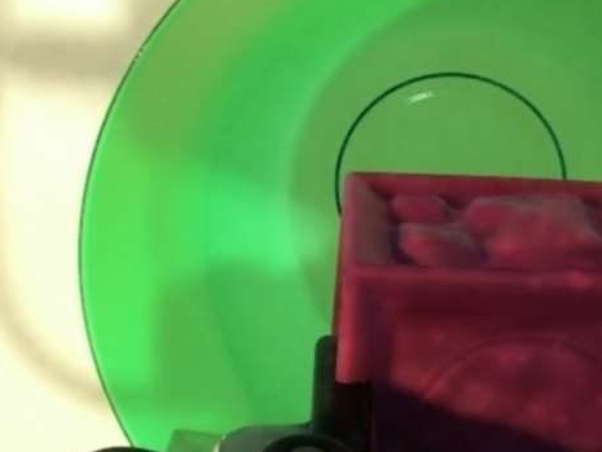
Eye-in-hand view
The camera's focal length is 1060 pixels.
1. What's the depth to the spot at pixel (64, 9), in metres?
The depth is 0.268 metres.
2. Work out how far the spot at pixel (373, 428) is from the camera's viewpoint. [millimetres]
Estimated at 135 millimetres.
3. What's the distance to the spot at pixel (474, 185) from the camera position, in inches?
It's roughly 7.4 inches from the lens.
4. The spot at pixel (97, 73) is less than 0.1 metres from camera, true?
no
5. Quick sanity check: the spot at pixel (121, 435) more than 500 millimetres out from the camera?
no
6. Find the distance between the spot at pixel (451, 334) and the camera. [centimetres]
Roughly 14.7 centimetres.
